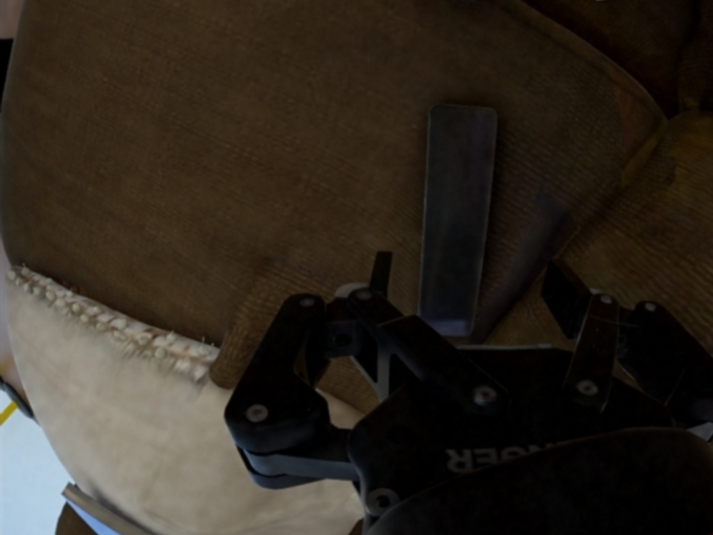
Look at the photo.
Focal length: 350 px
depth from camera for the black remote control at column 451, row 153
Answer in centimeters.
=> Roughly 18.9 centimeters from the viewpoint.
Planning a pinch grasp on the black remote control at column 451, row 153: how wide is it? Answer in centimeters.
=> 3.7 centimeters, roughly.
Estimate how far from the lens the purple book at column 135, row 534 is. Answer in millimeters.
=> Roughly 177 millimeters from the viewpoint.
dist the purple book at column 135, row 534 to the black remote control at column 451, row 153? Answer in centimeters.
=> 42.0 centimeters or so.
